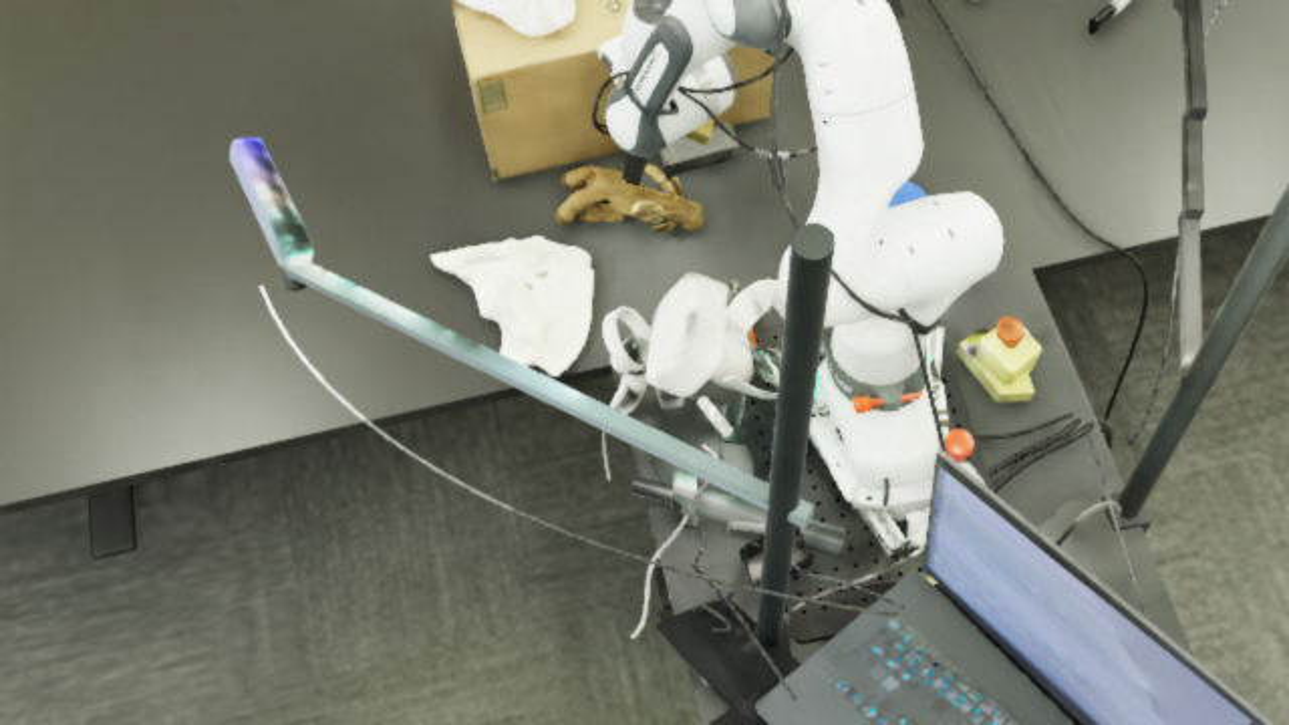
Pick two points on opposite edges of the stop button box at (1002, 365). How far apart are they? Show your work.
Actual size ≈ 9.1 cm
Edge pixels: (964, 363), (1033, 367)
Size in the image = sqrt((1033 - 964)^2 + (367 - 363)^2) = 69 px
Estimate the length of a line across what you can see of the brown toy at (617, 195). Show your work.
Actual size ≈ 19.1 cm
Edge pixels: (574, 192), (696, 202)
Size in the image = sqrt((696 - 574)^2 + (202 - 192)^2) = 122 px
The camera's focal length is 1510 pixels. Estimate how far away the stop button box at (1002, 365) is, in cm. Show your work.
Distance = focal length * actual size / size in the image = 1510 * 9.1 / 69 = 199.1 cm
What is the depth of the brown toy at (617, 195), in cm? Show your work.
Distance = focal length * actual size / size in the image = 1510 * 19.1 / 122 = 236.4 cm
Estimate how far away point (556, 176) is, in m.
2.430
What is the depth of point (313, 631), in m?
2.828
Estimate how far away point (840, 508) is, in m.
1.955
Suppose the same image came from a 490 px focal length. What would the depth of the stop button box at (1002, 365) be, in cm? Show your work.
Distance = focal length * actual size / size in the image = 490 * 9.1 / 69 = 64.6 cm
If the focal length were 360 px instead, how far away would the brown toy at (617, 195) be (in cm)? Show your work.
Distance = focal length * actual size / size in the image = 360 * 19.1 / 122 = 56.4 cm
